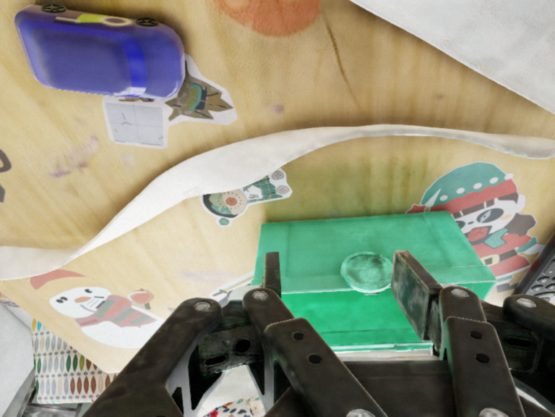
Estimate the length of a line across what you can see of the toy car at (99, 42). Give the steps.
True size ~ 3.3 cm
Opposite edges: (93, 93), (103, 15)
Size in the image = sqrt((103 - 93)**2 + (93 - 15)**2) = 79 px
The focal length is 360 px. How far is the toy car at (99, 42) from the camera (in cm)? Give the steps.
Distance from the camera = focal length * true size / size in the image = 360 * 3.3 / 79 = 15.0 cm
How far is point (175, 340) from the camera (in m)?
0.095
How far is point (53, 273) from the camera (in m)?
0.289
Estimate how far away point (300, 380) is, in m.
0.077
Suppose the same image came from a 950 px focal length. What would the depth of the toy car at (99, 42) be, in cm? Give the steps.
Distance from the camera = focal length * true size / size in the image = 950 * 3.3 / 79 = 39.7 cm
